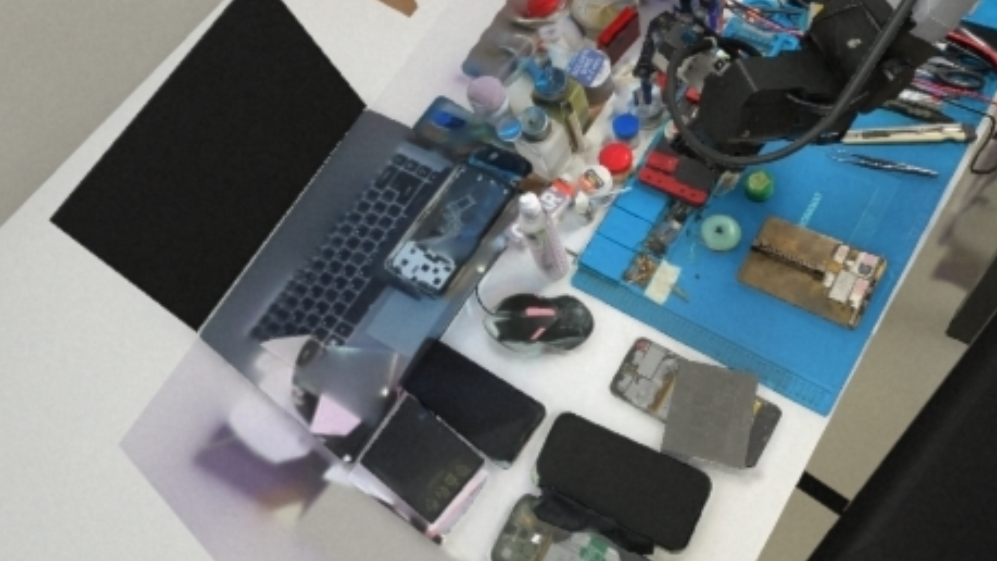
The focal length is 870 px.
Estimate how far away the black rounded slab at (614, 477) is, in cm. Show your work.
Actual size ≈ 16.1 cm
Edges: (543, 442), (699, 518)
Size in the image = √((699 − 543)² + (518 − 442)²) = 174 px
Depth = focal length × actual size / size in the image = 870 × 16.1 / 174 = 80.5 cm
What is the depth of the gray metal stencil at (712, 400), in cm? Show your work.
Actual size ≈ 9.7 cm
Edges: (701, 460), (720, 365)
Size in the image = √((720 − 701)² + (460 − 365)²) = 97 px
Depth = focal length × actual size / size in the image = 870 × 9.7 / 97 = 87.0 cm
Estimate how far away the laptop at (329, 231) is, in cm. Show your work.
Actual size ≈ 42.4 cm
Edges: (156, 89), (447, 328)
Size in the image = √((447 − 156)² + (328 − 89)²) = 377 px
Depth = focal length × actual size / size in the image = 870 × 42.4 / 377 = 97.8 cm
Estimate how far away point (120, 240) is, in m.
0.982
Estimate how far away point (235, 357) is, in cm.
104.1
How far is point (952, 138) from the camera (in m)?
0.911
